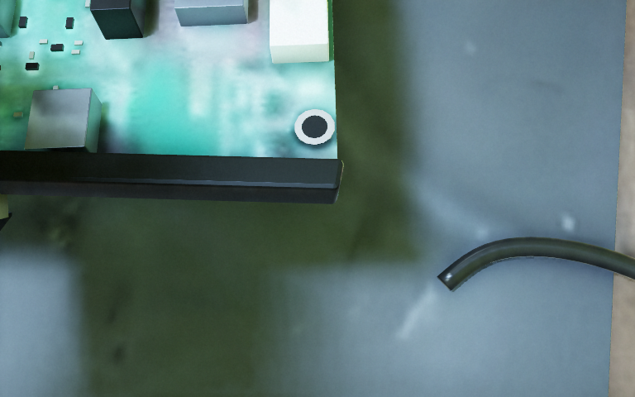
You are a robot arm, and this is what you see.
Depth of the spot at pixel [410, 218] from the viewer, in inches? 8.7 in
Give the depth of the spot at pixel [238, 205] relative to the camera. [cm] 22.6 cm
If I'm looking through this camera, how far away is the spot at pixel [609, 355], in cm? 20.5 cm
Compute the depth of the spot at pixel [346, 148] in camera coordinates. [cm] 22.9 cm
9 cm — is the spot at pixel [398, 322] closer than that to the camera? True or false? false
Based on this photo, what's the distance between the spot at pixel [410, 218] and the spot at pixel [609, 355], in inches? 2.6 in
